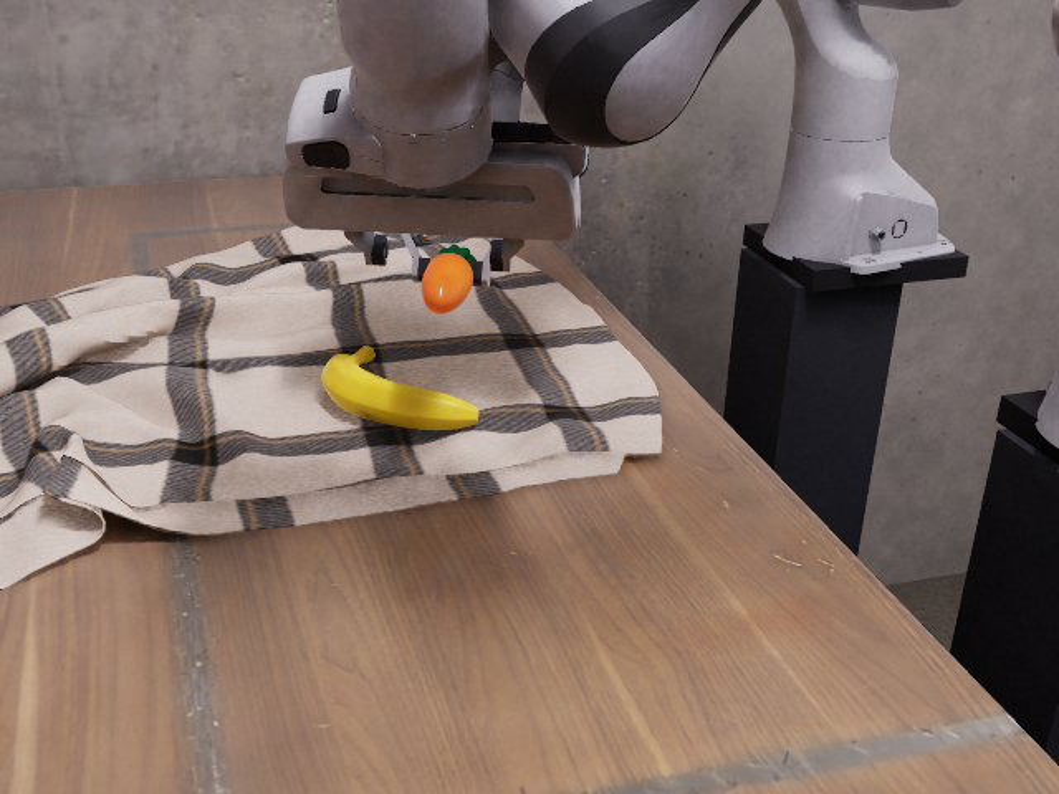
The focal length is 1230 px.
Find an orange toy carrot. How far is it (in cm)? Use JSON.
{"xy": [437, 288], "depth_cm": 94.0}
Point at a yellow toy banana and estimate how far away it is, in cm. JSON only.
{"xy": [348, 392], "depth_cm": 103.6}
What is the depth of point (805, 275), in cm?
139.0
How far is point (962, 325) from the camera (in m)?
2.19
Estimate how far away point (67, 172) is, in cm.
166.0
